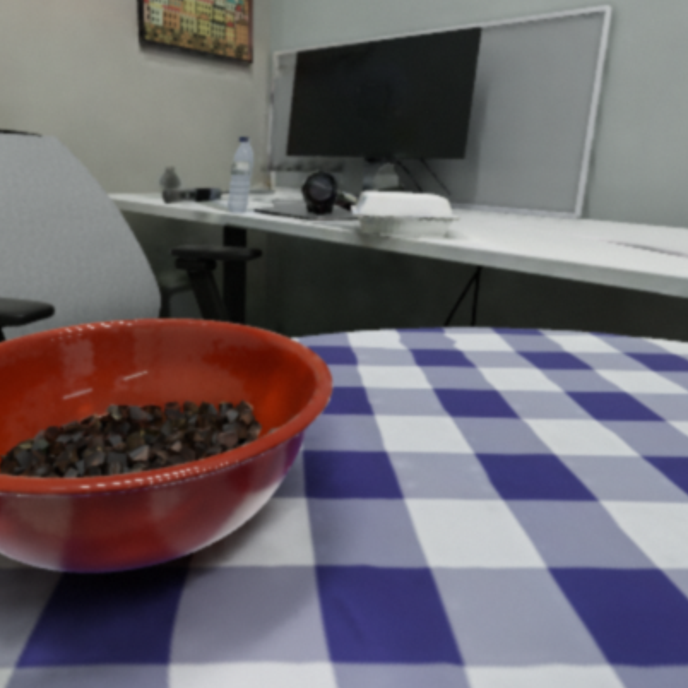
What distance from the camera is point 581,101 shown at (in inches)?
56.72

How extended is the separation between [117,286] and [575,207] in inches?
47.33

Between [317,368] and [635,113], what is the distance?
1516 millimetres

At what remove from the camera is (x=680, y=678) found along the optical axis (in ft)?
0.60

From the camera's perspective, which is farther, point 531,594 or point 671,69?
point 671,69

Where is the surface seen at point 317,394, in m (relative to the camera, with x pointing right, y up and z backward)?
(-0.011, -0.018, -0.217)

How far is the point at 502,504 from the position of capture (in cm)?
25.8

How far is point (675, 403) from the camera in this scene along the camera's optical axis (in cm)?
37.5

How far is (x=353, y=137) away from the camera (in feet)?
5.54

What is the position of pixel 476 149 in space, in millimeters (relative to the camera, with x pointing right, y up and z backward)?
(399, 594, -1634)

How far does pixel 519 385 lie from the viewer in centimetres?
38.8

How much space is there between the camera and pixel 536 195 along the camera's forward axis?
5.105 ft

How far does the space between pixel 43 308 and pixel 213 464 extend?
2.587ft

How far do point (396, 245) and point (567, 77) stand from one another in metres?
0.85

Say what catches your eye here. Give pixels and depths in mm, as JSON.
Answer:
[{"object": "screen", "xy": [428, 88], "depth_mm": 1531}, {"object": "takeout food container", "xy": [432, 218], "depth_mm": 1023}, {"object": "black round gadget", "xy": [319, 187], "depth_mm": 1226}, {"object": "water bottle", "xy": [243, 177], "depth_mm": 1262}, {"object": "desk chair", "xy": [29, 197], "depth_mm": 1141}, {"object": "red bowl", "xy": [274, 373], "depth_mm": 278}]

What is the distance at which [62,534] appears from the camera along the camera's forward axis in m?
0.17

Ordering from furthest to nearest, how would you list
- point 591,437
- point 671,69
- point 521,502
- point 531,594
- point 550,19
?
1. point 550,19
2. point 671,69
3. point 591,437
4. point 521,502
5. point 531,594

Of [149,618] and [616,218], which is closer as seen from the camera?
[149,618]
